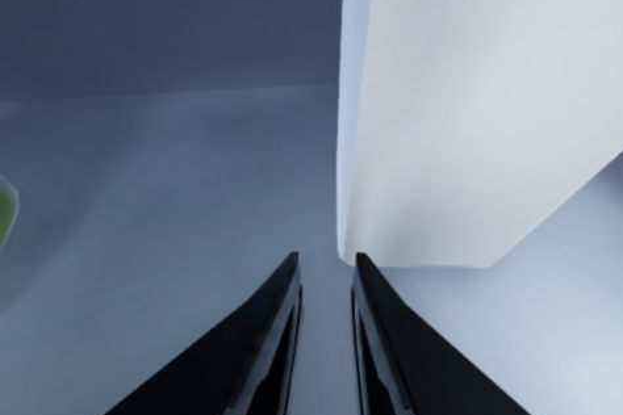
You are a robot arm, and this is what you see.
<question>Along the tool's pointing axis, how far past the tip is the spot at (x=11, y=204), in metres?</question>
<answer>Close to 0.025 metres.</answer>
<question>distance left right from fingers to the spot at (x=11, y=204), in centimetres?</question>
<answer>Estimate: 14.2 centimetres left.</answer>
